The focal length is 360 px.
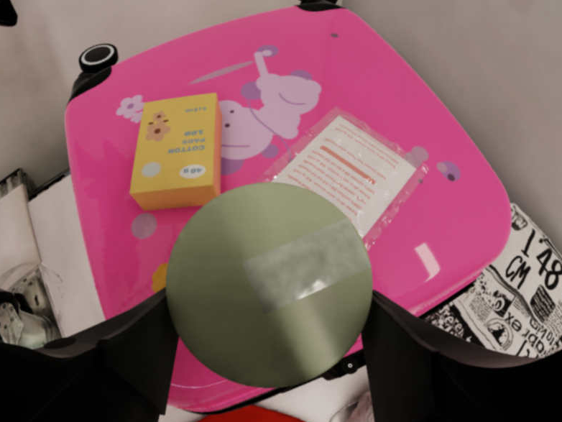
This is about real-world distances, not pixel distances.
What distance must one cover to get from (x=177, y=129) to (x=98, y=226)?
10.6cm

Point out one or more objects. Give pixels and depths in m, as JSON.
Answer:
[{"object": "small yellow box", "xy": [170, 142], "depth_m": 0.273}]

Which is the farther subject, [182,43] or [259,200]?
[182,43]

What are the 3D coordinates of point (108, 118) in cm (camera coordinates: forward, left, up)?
(33.2, 17.3, 9.8)

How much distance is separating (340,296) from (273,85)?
0.268 metres

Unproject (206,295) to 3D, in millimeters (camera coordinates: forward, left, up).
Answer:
(123, 26, -30)

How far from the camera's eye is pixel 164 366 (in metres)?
0.118

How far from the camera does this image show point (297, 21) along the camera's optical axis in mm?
396

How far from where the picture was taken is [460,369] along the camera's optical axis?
6.4cm

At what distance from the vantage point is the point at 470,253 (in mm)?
273

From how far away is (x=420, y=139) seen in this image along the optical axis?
0.317m

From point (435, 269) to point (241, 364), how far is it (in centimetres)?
20.3

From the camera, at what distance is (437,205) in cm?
28.7

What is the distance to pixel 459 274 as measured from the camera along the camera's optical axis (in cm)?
27.1

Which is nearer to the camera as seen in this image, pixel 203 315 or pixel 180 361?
pixel 203 315

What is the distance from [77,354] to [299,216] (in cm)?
8.9

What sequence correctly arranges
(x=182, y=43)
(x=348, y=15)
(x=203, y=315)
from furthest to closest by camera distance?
1. (x=348, y=15)
2. (x=182, y=43)
3. (x=203, y=315)

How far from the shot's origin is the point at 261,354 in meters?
0.117
